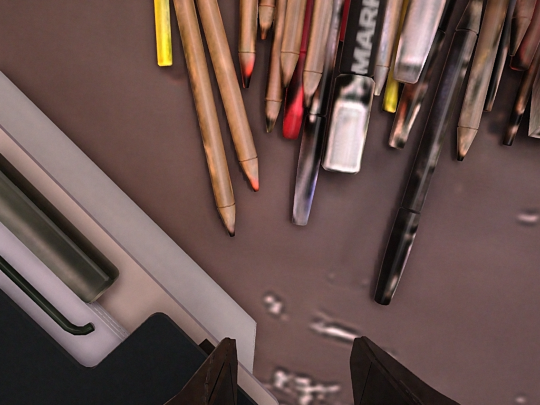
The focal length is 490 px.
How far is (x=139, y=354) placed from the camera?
0.520 feet

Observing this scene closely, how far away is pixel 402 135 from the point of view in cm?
21.8

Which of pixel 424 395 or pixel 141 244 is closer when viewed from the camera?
pixel 424 395

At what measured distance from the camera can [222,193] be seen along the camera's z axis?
22.3 cm

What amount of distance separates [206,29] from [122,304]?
0.120m

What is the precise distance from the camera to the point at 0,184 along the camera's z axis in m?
0.154

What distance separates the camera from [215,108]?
221 millimetres

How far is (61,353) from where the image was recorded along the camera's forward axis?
0.521ft

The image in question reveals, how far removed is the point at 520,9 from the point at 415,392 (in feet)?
0.614

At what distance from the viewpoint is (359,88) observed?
0.203m

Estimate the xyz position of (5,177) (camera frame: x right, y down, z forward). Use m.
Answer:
(-0.083, -0.008, 0.155)

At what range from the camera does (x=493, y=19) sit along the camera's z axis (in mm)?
211

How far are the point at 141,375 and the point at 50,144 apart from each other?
0.343 feet

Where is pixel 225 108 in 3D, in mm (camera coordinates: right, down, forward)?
(-20, -42, 219)

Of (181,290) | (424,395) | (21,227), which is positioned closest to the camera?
(424,395)

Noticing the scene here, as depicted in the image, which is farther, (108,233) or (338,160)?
(338,160)

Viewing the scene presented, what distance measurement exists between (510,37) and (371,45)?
0.063 meters
